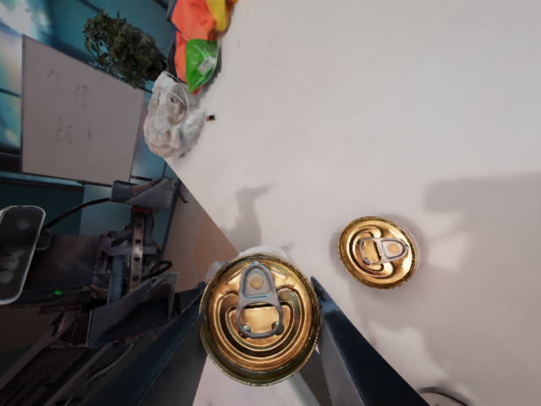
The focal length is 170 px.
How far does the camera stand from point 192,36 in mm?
506

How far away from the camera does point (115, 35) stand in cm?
57.1

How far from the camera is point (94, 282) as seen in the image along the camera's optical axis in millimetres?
171

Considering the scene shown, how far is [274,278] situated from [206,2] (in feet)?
2.179

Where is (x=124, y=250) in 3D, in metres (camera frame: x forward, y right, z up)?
(0.187, -0.157, -0.051)

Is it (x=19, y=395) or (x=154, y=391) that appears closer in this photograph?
(x=154, y=391)

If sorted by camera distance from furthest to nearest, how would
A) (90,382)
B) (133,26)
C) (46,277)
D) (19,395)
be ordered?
1. (133,26)
2. (90,382)
3. (19,395)
4. (46,277)

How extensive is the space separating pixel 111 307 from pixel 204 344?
0.128 meters

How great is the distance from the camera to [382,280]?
0.131m

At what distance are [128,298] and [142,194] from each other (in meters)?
0.100

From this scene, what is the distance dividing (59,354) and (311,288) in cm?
38.9

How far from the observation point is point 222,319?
8.0cm

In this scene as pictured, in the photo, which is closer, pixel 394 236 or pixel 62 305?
pixel 394 236

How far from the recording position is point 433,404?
0.386ft

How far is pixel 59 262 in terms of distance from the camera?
6.43 inches

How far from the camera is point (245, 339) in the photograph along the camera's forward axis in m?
0.079

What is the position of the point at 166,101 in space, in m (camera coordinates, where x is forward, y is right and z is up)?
(0.517, -0.309, 0.304)
